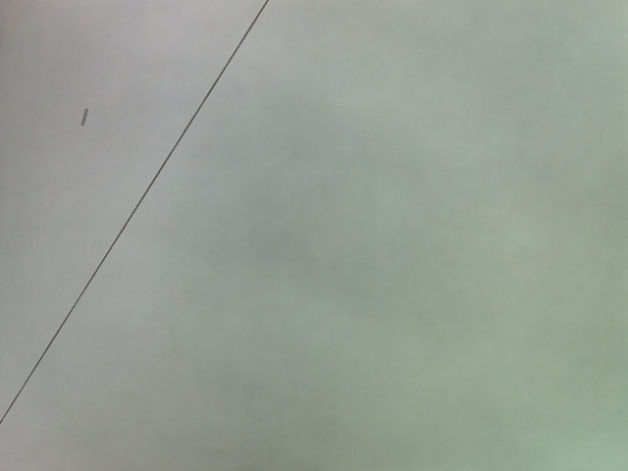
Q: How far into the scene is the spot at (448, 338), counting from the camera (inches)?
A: Looks like 9.4in.
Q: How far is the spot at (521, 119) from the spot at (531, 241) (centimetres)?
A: Roughly 5.3cm in a straight line.
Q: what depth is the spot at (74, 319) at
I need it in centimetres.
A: It's 26.4cm away.
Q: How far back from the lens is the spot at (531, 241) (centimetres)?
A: About 23.4cm.
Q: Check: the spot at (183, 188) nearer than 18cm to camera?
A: No
